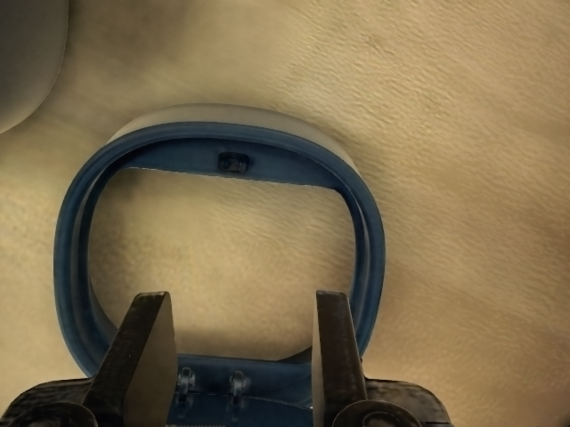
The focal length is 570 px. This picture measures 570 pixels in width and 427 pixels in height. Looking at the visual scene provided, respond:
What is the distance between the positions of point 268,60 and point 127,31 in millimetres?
60

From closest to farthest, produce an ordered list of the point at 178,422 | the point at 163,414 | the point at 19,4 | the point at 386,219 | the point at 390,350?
the point at 163,414 → the point at 19,4 → the point at 178,422 → the point at 386,219 → the point at 390,350

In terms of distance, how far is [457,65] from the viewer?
250mm

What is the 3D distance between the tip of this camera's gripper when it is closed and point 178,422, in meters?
0.116

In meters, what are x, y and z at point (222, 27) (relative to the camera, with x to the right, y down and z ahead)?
(-0.026, -0.078, 0.240)

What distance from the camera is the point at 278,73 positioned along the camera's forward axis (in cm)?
24.7

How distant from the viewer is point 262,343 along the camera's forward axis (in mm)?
293

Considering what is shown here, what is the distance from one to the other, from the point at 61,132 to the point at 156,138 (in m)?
0.066

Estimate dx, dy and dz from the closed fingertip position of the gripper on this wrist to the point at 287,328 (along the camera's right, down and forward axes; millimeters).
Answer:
(10, 34, 171)

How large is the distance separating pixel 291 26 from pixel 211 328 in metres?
0.151

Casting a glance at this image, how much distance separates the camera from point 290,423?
0.228 m

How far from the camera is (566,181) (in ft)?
0.888

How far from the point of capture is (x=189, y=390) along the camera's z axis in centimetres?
26.4

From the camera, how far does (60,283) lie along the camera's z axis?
228mm

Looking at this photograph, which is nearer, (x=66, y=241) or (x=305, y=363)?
(x=66, y=241)

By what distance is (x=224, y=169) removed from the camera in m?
0.229

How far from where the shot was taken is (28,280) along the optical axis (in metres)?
0.275

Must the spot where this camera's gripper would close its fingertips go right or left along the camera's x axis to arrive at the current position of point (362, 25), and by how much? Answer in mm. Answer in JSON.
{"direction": "right", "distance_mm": 42}

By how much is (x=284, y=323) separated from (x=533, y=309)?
0.421ft

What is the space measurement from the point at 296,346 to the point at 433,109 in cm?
13.6

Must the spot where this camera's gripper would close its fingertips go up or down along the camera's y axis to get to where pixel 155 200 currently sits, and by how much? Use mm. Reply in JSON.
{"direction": "up", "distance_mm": 31}

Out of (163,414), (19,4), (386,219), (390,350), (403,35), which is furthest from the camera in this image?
(390,350)

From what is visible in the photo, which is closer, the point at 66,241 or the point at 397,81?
the point at 66,241

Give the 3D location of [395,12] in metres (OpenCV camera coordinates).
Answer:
(0.047, -0.085, 0.241)

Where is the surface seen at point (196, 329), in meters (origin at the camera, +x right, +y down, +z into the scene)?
(-0.045, 0.059, 0.288)

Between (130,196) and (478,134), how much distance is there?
0.532 ft

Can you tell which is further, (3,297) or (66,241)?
(3,297)
